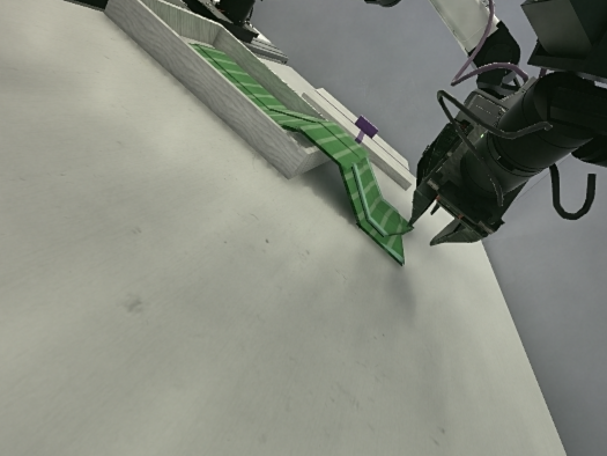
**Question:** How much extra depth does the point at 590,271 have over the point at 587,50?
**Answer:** It's 328 mm deeper.

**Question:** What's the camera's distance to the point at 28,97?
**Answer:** Roughly 243 mm.

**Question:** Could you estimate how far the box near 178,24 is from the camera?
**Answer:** The box near 178,24 sits about 527 mm away.

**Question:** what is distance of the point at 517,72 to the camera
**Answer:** Around 427 mm.

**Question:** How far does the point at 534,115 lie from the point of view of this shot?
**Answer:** Roughly 251 mm.

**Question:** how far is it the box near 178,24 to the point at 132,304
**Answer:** Roughly 490 mm in a straight line.

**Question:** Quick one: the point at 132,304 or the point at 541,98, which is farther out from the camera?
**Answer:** The point at 541,98.

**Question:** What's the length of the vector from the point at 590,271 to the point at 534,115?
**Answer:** approx 450 mm

